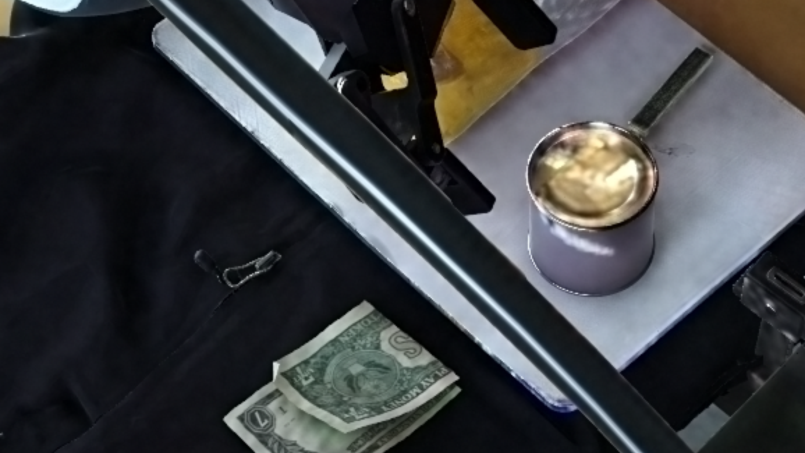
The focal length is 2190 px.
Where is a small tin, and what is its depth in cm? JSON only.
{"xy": [574, 233], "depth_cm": 95.6}
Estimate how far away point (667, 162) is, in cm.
103.5
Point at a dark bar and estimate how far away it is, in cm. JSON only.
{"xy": [663, 96], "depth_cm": 105.2}
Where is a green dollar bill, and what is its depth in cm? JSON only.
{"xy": [373, 392], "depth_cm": 96.8}
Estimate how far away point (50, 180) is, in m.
1.043
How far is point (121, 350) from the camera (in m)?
0.991
